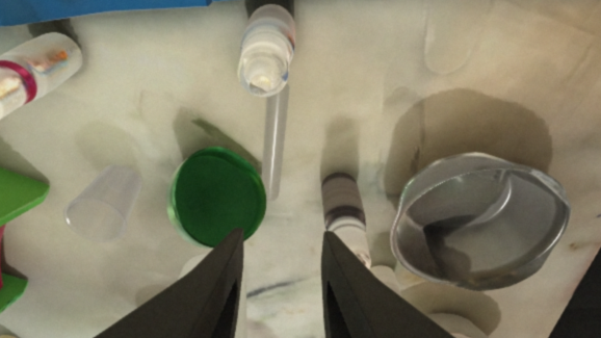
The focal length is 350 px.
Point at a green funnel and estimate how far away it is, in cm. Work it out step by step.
Position in the image: (213, 200)
Opposite edges: (166, 206), (264, 186)
Apparent size = sqrt((264 - 166)**2 + (206 - 186)**2) = 100 px
Actual size ~ 5.6 cm
Depth = focal length * actual size / apparent size = 350 * 5.6 / 100 = 19.6 cm
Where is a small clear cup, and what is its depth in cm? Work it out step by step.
Position in the image: (82, 214)
Opposite edges: (88, 184), (126, 225)
Apparent size = sqrt((126 - 88)**2 + (225 - 184)**2) = 56 px
Actual size ~ 3.1 cm
Depth = focal length * actual size / apparent size = 350 * 3.1 / 56 = 19.4 cm
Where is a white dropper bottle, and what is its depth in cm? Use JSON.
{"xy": [41, 59], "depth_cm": 14.7}
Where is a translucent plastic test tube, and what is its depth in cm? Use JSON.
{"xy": [268, 174], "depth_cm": 19.6}
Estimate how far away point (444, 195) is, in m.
0.212
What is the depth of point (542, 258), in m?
0.198
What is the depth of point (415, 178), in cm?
17.1
